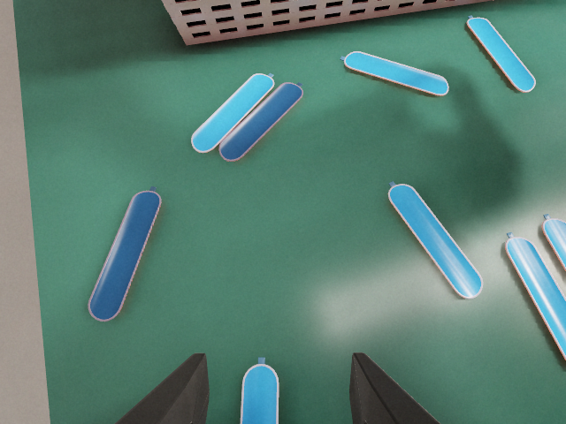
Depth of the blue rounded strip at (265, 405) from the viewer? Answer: 13 cm
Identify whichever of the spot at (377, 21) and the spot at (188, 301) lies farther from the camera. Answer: the spot at (377, 21)
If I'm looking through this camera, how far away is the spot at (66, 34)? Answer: 21 cm
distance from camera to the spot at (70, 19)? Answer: 21 cm
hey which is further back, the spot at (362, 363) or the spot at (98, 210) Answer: the spot at (98, 210)
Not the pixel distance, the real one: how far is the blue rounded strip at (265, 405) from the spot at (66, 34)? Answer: 23 cm
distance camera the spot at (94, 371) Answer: 14 cm
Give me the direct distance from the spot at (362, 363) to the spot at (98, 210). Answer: 14 cm
